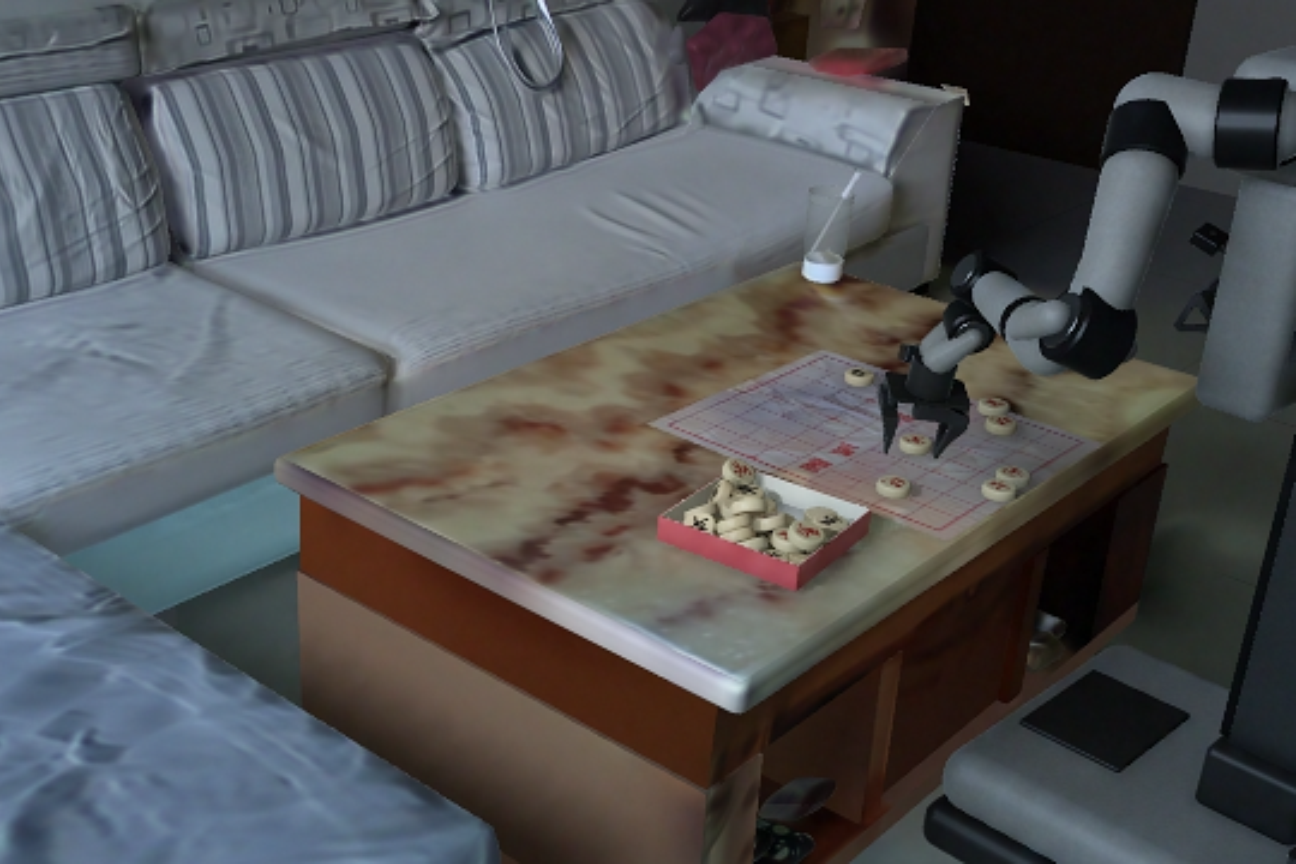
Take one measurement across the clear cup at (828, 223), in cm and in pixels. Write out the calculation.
Physical size ≈ 15.1 cm
Opposite edges: (824, 263), (832, 184)
Apparent size = √((832 - 824)² + (263 - 184)²) = 79 px
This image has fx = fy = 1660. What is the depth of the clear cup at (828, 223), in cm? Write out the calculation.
Distance from the camera = focal length · physical size / apparent size = 1660 · 15.1 / 79 = 317.3 cm
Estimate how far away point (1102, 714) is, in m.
2.282
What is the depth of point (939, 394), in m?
2.097
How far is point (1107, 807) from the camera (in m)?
2.102
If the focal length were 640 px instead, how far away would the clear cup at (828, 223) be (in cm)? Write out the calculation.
Distance from the camera = focal length · physical size / apparent size = 640 · 15.1 / 79 = 122.3 cm
